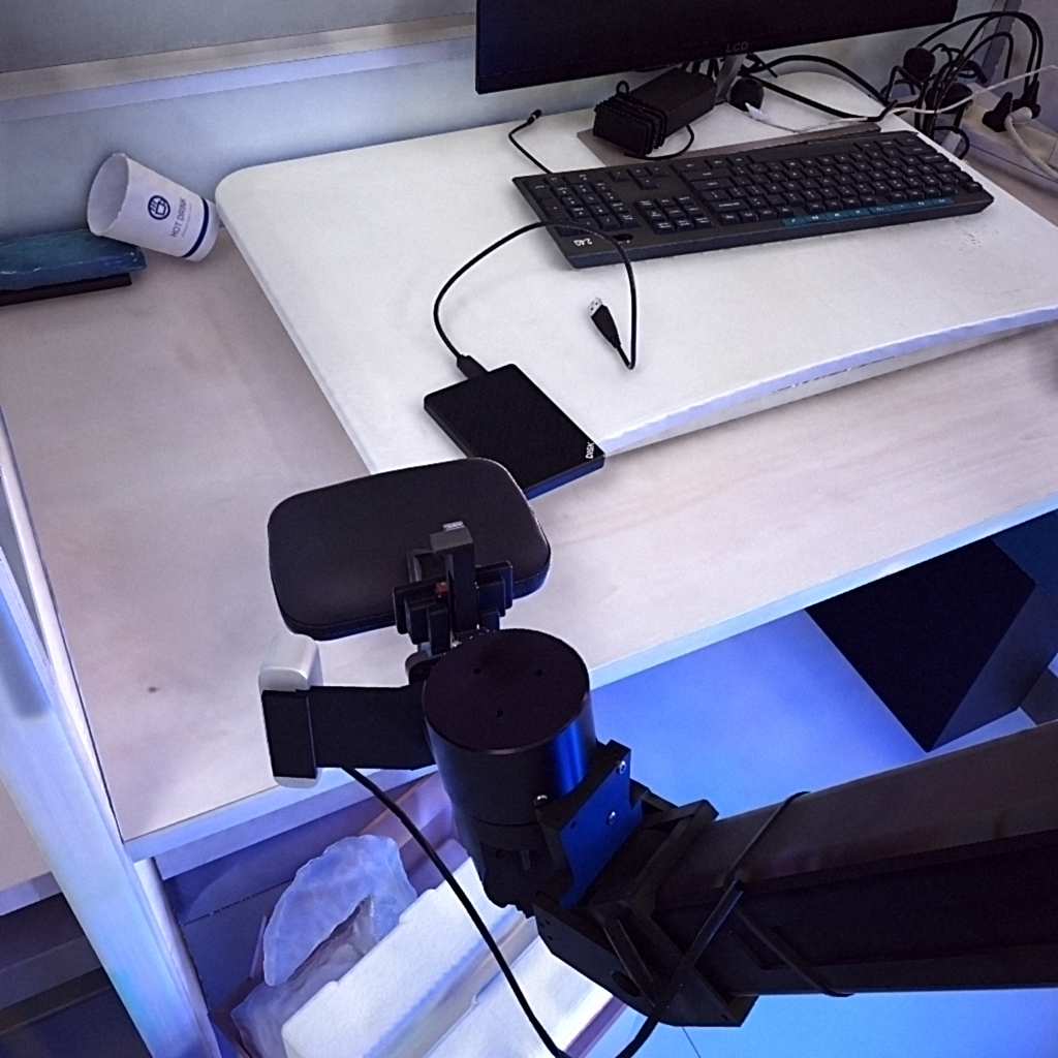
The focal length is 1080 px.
<question>Does a 1 inch opening suffice to grasp the paper cup at pixel <150, 213> across its width? Answer in JSON.</question>
<answer>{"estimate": false}</answer>
<question>How far apart are the black portable hard drive at pixel <528, 446> and the paper cup at pixel <150, 213> in real space, point to point, in inches? Answer in JSON.</question>
<answer>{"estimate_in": 16.4}</answer>
